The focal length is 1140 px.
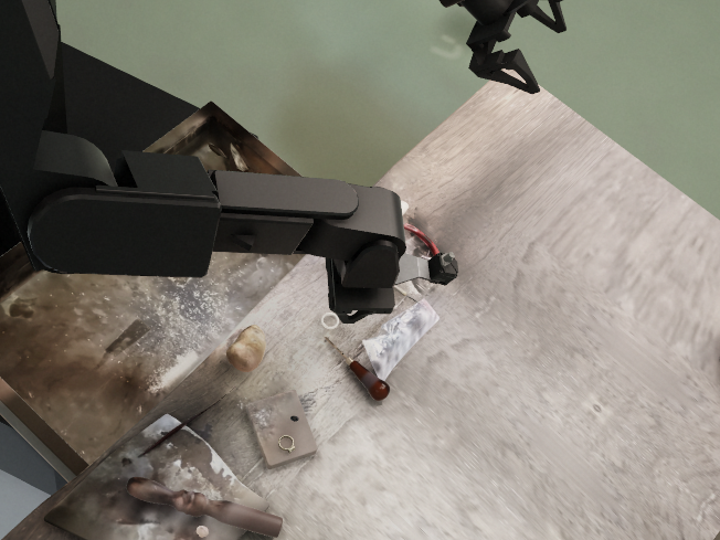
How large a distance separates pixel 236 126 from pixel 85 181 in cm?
57.8

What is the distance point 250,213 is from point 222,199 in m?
0.03

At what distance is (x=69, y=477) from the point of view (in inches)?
51.89

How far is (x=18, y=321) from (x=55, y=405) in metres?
0.13

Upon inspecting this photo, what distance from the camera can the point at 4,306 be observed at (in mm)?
1436

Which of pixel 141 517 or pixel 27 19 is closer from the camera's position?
pixel 27 19

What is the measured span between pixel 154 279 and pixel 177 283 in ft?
0.10

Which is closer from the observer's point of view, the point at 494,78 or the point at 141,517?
the point at 141,517

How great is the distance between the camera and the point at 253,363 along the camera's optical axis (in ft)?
4.32

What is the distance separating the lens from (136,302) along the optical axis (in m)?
1.46

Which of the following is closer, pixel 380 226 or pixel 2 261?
pixel 380 226

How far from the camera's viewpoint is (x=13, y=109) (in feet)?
3.07

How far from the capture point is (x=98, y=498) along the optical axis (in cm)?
121.6

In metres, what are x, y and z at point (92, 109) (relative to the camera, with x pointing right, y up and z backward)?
(-0.423, 0.253, -1.805)

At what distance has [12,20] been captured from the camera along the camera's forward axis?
89.6cm

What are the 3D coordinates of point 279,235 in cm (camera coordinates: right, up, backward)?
(-7.8, 3.3, -111.4)

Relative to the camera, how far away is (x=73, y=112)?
1796 millimetres
